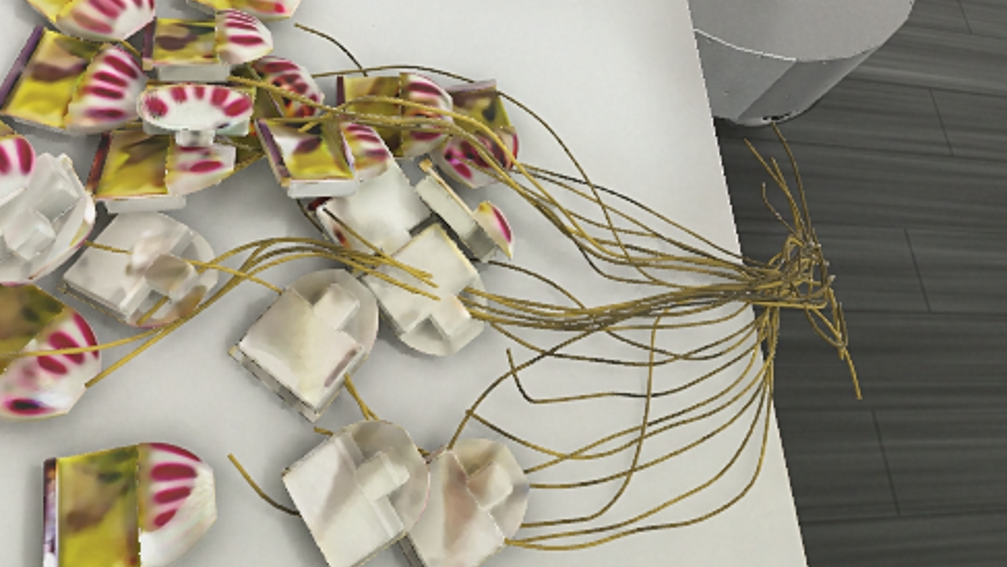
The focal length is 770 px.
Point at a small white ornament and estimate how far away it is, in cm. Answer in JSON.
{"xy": [389, 485], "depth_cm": 21.3}
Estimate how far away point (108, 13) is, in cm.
26.6
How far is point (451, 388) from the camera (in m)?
0.26
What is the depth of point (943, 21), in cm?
160.2
